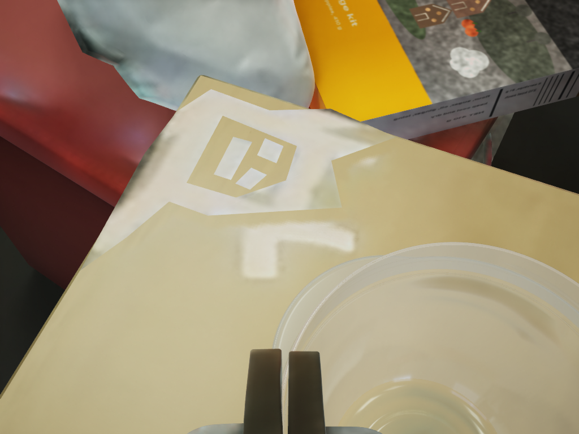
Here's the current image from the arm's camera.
range delta the spot at pixel (x=540, y=152) minus the spot at pixel (x=456, y=78): 70.5 cm
nearer item, the spot at pixel (x=279, y=377) vs the spot at pixel (x=413, y=129): The spot at pixel (x=279, y=377)
farther object (the spot at pixel (x=208, y=433) | the spot at pixel (x=264, y=82)): The spot at pixel (x=264, y=82)
the spot at pixel (x=253, y=61) depth value: 48.4 cm
